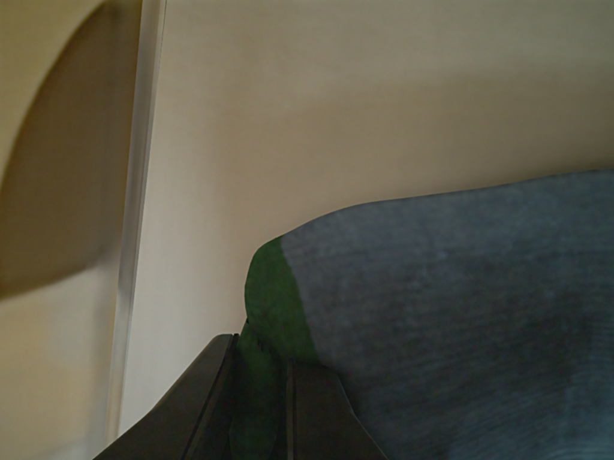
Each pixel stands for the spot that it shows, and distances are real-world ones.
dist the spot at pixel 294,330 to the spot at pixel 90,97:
15.0 cm
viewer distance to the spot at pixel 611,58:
11.3 cm
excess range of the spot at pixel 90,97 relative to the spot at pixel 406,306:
12.6 cm
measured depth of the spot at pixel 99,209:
25.1 cm
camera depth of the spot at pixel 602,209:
9.2 cm
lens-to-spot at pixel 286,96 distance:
16.0 cm
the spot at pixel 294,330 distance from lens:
10.8 cm
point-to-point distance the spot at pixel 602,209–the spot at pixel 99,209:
19.4 cm
